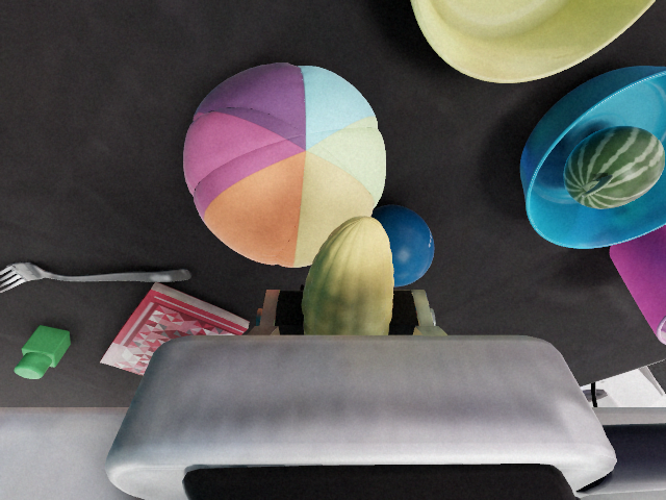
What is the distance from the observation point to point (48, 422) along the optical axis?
3.26 inches

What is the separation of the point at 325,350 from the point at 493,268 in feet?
0.991

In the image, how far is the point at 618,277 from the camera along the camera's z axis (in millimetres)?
337

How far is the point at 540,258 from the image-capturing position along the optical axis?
0.321 m

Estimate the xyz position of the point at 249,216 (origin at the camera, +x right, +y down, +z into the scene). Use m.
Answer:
(-0.037, -0.015, 0.154)

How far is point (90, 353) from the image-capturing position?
432 millimetres

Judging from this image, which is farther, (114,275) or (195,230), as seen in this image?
(114,275)

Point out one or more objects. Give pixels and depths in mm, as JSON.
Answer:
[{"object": "multicoloured ball", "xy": [321, 174], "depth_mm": 151}, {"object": "elongated vegetable", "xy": [360, 302], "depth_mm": 100}, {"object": "green striped sphere", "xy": [606, 168], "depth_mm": 205}, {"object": "small green toy", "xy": [44, 348], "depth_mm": 376}, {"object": "silver fork", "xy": [26, 268], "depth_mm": 327}]

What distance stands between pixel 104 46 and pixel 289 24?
0.364 feet

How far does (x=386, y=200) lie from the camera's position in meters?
0.279

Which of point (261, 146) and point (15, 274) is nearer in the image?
point (261, 146)

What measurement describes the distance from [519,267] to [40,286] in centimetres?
47.0

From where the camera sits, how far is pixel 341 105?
156 mm

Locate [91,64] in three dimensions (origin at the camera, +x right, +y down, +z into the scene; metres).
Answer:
(-0.148, -0.113, 0.213)

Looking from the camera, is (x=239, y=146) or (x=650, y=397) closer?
(x=239, y=146)

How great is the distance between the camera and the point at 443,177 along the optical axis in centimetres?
26.4

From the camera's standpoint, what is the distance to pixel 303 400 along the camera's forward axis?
6.1 centimetres

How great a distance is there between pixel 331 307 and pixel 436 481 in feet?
0.180
